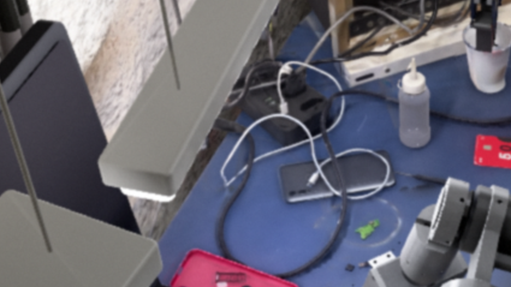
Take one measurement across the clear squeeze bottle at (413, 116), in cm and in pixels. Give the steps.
Actual size ≈ 4.2 cm
Opposite edges: (399, 117), (428, 116)
Size in the image = √((428 - 399)² + (117 - 116)²) = 29 px
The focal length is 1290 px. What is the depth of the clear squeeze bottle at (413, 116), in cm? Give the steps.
Distance = focal length · actual size / size in the image = 1290 · 4.2 / 29 = 186.8 cm
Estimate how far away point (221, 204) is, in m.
1.78
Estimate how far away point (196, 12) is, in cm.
113.4
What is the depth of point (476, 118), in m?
1.87
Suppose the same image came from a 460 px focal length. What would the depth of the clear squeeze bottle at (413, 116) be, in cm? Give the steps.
Distance = focal length · actual size / size in the image = 460 · 4.2 / 29 = 66.6 cm
